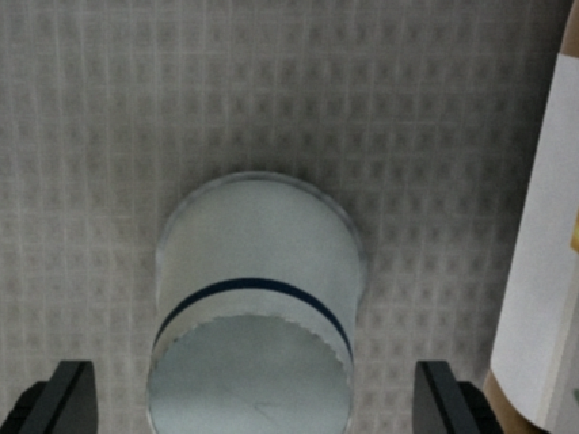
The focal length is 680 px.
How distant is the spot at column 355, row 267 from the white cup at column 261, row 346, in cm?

The actual distance between the white cup at column 261, row 346 and the spot at column 355, row 267 is close to 7.4 cm.

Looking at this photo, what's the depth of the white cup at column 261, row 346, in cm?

From where the picture was taken, the white cup at column 261, row 346 is about 16.1 cm away.

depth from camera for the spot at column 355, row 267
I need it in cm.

The distance from the camera to the spot at column 355, row 267 is 22.8 cm.

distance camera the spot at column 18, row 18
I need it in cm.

The spot at column 18, row 18 is at a depth of 21.5 cm.

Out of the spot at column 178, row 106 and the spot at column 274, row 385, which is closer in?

Weighing the spot at column 178, row 106 against the spot at column 274, row 385 for camera distance, the nearer is the spot at column 274, row 385.

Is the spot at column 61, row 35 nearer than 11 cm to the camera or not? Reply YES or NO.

NO.

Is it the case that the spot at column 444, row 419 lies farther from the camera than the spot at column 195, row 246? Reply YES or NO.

NO.

